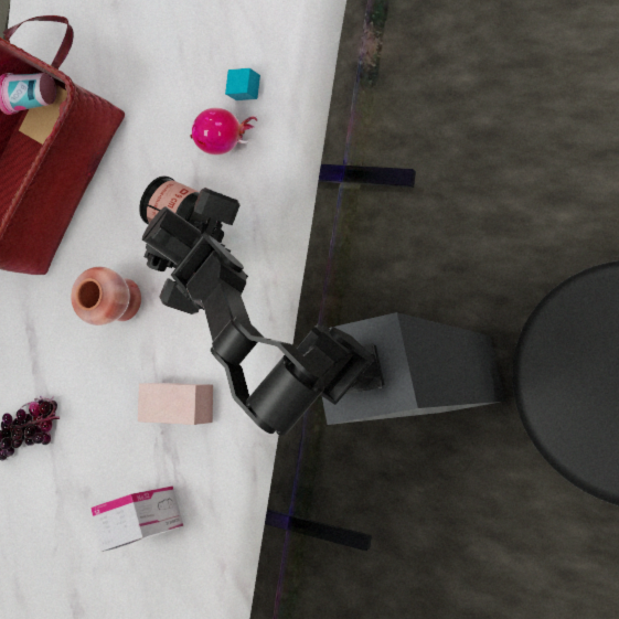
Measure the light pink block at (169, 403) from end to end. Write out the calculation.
True size ≈ 11.8 cm
Edges: (138, 403), (212, 403)
Size in the image = 212 − 138 = 74 px
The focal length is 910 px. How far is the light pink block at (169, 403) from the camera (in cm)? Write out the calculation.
Distance = focal length × true size ÷ size in the image = 910 × 11.8 ÷ 74 = 145.1 cm
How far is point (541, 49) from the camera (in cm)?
202.0
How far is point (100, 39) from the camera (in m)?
1.673
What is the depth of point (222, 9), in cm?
156.3
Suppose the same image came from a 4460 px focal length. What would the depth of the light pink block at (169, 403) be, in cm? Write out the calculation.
Distance = focal length × true size ÷ size in the image = 4460 × 11.8 ÷ 74 = 711.2 cm
